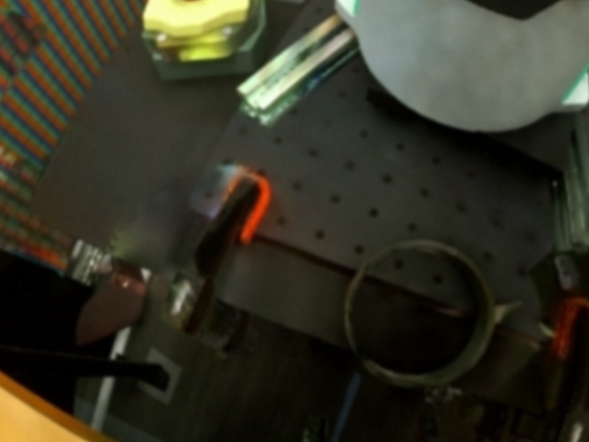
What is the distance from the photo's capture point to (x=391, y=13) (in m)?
0.216

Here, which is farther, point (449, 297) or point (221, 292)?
point (221, 292)

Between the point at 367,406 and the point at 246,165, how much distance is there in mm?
898

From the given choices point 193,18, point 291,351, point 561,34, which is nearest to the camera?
point 561,34

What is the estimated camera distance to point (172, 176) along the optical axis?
0.294 metres

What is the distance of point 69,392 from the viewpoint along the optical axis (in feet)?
3.165

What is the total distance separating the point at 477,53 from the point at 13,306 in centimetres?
95.7

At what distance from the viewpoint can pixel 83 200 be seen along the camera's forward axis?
0.295 meters

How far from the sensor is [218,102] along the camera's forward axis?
31.3 cm

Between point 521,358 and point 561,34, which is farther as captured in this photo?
point 521,358

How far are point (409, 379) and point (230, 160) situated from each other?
17.7cm

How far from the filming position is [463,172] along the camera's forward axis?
266 millimetres

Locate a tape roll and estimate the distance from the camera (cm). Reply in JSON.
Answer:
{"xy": [479, 290], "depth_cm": 22.1}

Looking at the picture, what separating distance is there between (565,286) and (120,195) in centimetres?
30.9

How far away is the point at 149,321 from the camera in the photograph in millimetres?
1112

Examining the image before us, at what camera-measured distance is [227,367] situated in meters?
1.055

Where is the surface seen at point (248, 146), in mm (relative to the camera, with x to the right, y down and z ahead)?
(-31, -50, 283)

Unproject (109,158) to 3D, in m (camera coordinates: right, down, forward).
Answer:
(-0.140, -0.050, 0.305)
